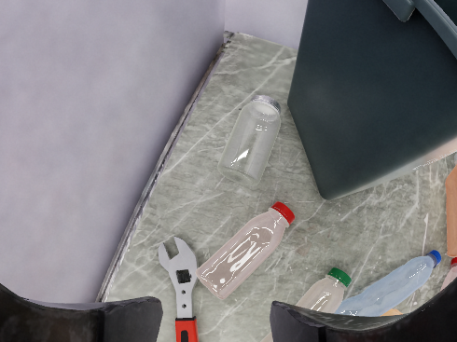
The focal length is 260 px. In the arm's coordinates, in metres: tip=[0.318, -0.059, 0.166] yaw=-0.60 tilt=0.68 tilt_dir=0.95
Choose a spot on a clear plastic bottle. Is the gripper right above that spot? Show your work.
Clear plastic bottle: at (239, 164)
Where the gripper would land: (220, 271)
Offset right in the picture ≈ 0.024 m
Offset up in the picture ≈ 0.145 m
Picture right, in the arm's axes = (cos(yaw), sin(yaw)) = (cos(-0.60), sin(-0.60)) = (0.825, -0.565)
Picture up, in the arm's axes = (-sin(yaw), cos(yaw)) = (0.565, 0.825)
Move = offset right * picture right + offset up * picture up = 0.024 * (0.825, -0.565) + 0.145 * (0.565, 0.825) = (0.102, 0.106) m
Goal = tip + move = (0.318, -0.059) + (0.102, 0.106) = (0.420, 0.047) m
Distance to move = sqrt(0.102^2 + 0.106^2) = 0.147 m
Lined up (within 0.02 m)? 0.147 >= 0.02, so no
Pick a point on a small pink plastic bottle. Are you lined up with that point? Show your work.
Small pink plastic bottle: at (230, 263)
Where the gripper would land: (220, 271)
Offset right in the picture ≈ 0.013 m
Offset up in the picture ≈ 0.010 m
Picture right, in the arm's axes = (cos(yaw), sin(yaw)) = (cos(-0.60), sin(-0.60)) = (0.825, -0.565)
Picture up, in the arm's axes = (-sin(yaw), cos(yaw)) = (0.565, 0.825)
Move = offset right * picture right + offset up * picture up = 0.013 * (0.825, -0.565) + 0.010 * (0.565, 0.825) = (0.016, 0.001) m
Goal = tip + move = (0.318, -0.059) + (0.016, 0.001) = (0.334, -0.058) m
Distance to move = sqrt(0.016^2 + 0.001^2) = 0.016 m
Lined up (within 0.02 m)? 0.016 < 0.02, so yes
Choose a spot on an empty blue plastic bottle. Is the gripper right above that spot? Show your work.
Empty blue plastic bottle: at (385, 295)
Where the gripper would land: (220, 271)
Offset right in the picture ≈ 0.245 m
Offset up in the picture ≈ -0.062 m
Picture right, in the arm's axes = (cos(yaw), sin(yaw)) = (cos(-0.60), sin(-0.60)) = (0.825, -0.565)
Picture up, in the arm's axes = (-sin(yaw), cos(yaw)) = (0.565, 0.825)
Move = offset right * picture right + offset up * picture up = 0.245 * (0.825, -0.565) + (-0.062) * (0.565, 0.825) = (0.167, -0.190) m
Goal = tip + move = (0.318, -0.059) + (0.167, -0.190) = (0.485, -0.249) m
Distance to move = sqrt(0.167^2 + (-0.190)^2) = 0.253 m
Lined up (within 0.02 m)? 0.253 >= 0.02, so no
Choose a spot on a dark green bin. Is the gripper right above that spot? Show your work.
Dark green bin: at (362, 121)
Where the gripper would land: (220, 271)
Offset right in the picture ≈ 0.143 m
Offset up in the picture ≈ 0.142 m
Picture right, in the arm's axes = (cos(yaw), sin(yaw)) = (cos(-0.60), sin(-0.60)) = (0.825, -0.565)
Picture up, in the arm's axes = (-sin(yaw), cos(yaw)) = (0.565, 0.825)
Move = offset right * picture right + offset up * picture up = 0.143 * (0.825, -0.565) + 0.142 * (0.565, 0.825) = (0.198, 0.036) m
Goal = tip + move = (0.318, -0.059) + (0.198, 0.036) = (0.516, -0.023) m
Distance to move = sqrt(0.198^2 + 0.036^2) = 0.201 m
Lined up (within 0.02 m)? 0.201 >= 0.02, so no
